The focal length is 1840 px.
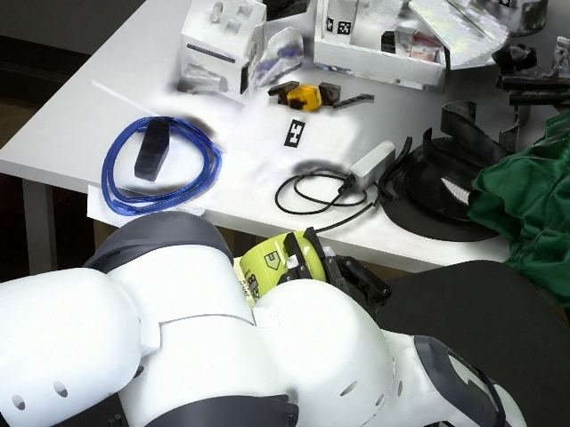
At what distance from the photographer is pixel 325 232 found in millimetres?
2272

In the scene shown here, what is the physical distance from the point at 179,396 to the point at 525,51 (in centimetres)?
124.9

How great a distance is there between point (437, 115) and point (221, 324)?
1222mm

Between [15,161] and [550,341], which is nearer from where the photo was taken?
[550,341]

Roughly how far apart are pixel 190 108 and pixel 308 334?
3.866ft

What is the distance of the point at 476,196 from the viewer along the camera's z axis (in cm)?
223.8

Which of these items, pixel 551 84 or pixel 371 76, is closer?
pixel 551 84

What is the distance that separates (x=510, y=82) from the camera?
239.2cm

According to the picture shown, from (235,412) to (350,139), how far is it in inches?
46.75

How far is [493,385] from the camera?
5.474 feet

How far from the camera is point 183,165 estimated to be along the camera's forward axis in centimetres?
239.1

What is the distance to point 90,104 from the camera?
2514 millimetres

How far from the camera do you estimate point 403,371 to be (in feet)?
4.84

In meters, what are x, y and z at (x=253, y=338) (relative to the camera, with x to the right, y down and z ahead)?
(-0.023, 0.092, 1.346)

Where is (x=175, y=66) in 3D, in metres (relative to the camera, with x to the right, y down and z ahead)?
(-0.155, -0.209, 2.602)

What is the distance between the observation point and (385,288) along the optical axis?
1.85m

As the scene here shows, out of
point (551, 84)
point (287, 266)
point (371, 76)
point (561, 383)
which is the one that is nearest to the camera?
point (287, 266)

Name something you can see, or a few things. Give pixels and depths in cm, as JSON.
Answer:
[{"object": "charger", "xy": [374, 161], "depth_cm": 235.5}]
